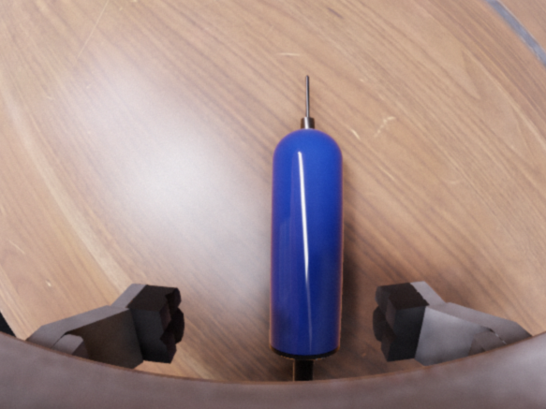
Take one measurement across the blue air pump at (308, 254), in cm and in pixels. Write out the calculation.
True span ≈ 3.4 cm
Endpoints: (270, 254), (342, 255)
Span in the image = √((342 − 270)² + (255 − 254)²) = 72 px
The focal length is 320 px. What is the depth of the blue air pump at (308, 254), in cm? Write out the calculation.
Depth = focal length × true span / span in the image = 320 × 3.4 / 72 = 15.1 cm
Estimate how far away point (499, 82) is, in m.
0.194
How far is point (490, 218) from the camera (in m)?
0.178
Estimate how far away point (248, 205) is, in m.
0.174
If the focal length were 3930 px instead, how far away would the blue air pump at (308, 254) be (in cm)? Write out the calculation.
Depth = focal length × true span / span in the image = 3930 × 3.4 / 72 = 185.6 cm
